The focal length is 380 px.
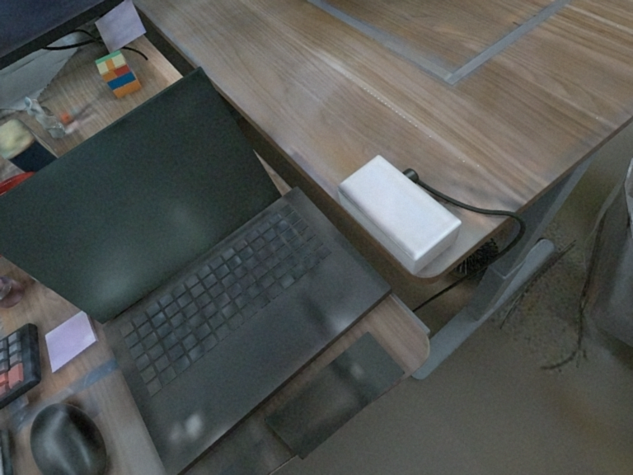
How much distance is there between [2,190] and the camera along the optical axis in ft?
2.139

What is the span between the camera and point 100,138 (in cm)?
45.1

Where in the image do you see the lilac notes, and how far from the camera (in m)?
(72, 340), 0.526 m

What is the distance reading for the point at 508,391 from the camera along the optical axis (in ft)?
3.707

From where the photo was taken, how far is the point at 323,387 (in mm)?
434

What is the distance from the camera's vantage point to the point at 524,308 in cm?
123.3

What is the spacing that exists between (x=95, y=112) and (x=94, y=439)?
2.047 feet

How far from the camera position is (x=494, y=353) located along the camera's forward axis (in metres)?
1.186

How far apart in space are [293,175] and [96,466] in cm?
136.1

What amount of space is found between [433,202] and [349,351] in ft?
0.658

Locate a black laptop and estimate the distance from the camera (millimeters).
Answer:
(230, 234), 548 millimeters

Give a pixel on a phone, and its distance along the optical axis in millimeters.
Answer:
(365, 365), 437 millimeters

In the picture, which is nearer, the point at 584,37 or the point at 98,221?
the point at 98,221

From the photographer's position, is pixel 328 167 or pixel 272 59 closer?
pixel 328 167

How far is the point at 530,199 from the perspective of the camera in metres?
0.469

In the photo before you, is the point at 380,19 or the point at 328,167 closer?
the point at 328,167

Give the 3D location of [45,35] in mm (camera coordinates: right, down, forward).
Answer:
(-521, -388, 729)

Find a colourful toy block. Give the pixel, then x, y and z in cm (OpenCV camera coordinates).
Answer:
(119, 73), at (-39.1, -32.4, 74.9)

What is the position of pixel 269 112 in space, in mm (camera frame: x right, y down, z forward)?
(-78, -207, 627)

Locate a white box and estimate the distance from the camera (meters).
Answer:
(380, 197), 0.455 meters

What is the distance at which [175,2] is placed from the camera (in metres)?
0.853

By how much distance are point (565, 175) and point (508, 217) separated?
0.109 meters

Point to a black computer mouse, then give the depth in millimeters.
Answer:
[77,435], 439 millimeters
